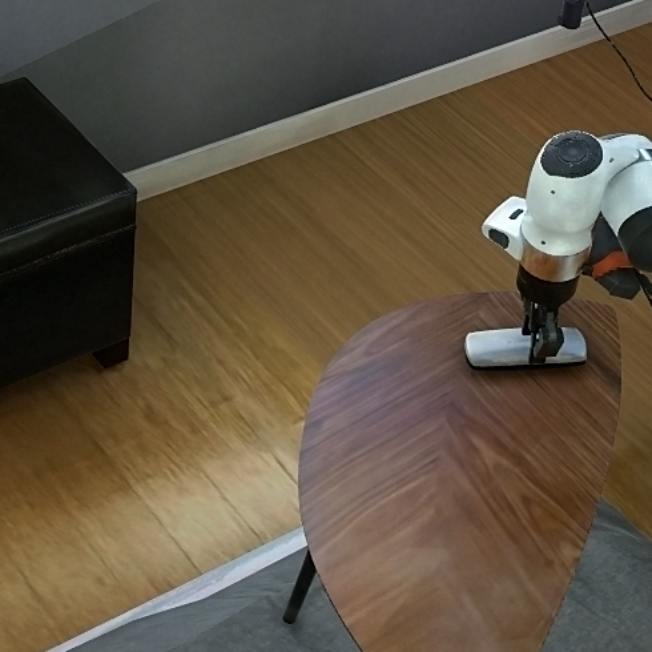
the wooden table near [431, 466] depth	7 feet
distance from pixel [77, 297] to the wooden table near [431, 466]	5 feet
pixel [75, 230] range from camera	11 feet
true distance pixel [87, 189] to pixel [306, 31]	3 feet
